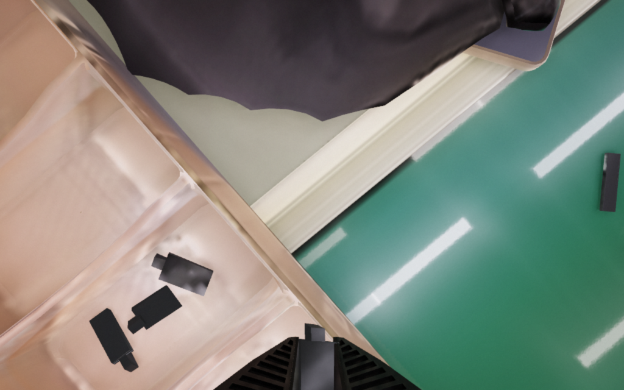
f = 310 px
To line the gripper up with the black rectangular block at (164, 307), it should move 9.3 centimeters to the left and 0.5 centimeters up.
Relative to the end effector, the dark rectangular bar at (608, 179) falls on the right.
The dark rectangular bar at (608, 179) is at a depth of 20.3 centimeters.
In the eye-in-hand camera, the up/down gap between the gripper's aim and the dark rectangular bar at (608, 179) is 8.5 centimeters up.
